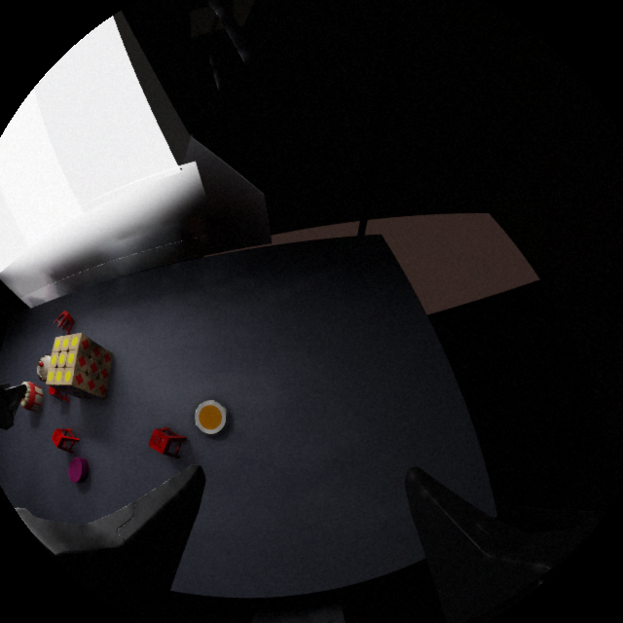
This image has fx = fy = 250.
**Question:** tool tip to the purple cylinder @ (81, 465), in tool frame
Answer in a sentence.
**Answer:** That's 37.5 centimeters to the left, 20.3 centimeters down and 10.0 centimeters forward.

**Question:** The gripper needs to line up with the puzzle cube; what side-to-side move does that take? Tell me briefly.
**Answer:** Maybe 34.8 centimeters to the left.

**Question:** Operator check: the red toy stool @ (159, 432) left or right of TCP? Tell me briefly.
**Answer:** left

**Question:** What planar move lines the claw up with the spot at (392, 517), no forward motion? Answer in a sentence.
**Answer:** Translate 10.9 centimeters to the right and 21.8 centimeters down.

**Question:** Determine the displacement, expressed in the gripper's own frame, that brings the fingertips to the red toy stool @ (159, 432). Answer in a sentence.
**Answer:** Measured from the fingertips in the gripper frame, the red toy stool @ (159, 432) lies 19.3 centimeters to the left, 11.1 centimeters down and 14.7 centimeters forward.

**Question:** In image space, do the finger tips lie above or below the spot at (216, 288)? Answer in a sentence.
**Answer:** The finger tips appear below the spot at (216, 288) in the photo.

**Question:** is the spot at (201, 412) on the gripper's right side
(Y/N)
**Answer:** N

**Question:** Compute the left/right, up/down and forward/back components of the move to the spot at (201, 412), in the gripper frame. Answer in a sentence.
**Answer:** In the tool frame, the offset from the fingertips to the spot at (201, 412) is 14.7 centimeters to the left, 10.1 centimeters down and 19.5 centimeters forward.

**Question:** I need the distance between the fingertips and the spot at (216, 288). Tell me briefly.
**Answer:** Roughly 37.8 centimeters.

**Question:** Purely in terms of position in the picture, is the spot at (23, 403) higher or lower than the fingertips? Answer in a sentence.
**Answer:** The spot at (23, 403) is higher in the picture.

